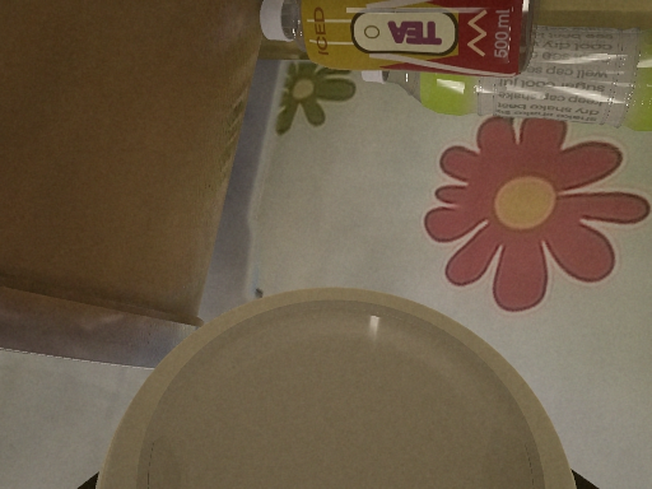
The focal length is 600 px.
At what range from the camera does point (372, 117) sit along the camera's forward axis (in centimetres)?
49.3

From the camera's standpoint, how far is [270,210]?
0.509 meters

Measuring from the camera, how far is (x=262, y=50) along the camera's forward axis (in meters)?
0.528

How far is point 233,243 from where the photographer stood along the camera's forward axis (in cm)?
51.6

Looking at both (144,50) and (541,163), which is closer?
(144,50)

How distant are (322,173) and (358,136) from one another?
42 millimetres

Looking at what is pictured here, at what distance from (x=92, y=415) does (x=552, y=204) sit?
0.420m

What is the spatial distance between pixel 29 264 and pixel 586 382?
0.341 m

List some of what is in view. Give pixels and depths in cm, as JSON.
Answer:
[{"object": "liner bag", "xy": [162, 340], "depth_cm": 32.0}]

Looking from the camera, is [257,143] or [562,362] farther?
[257,143]

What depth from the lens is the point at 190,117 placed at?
0.338 metres

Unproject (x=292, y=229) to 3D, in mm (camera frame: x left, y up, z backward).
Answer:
(28, 12, -495)

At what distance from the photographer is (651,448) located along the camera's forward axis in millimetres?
372

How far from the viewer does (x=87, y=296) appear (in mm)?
287

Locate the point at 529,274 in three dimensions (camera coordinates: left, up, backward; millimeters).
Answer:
(-145, -21, -425)

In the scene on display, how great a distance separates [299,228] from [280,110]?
113mm

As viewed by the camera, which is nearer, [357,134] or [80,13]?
[80,13]

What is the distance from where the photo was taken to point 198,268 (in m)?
0.365
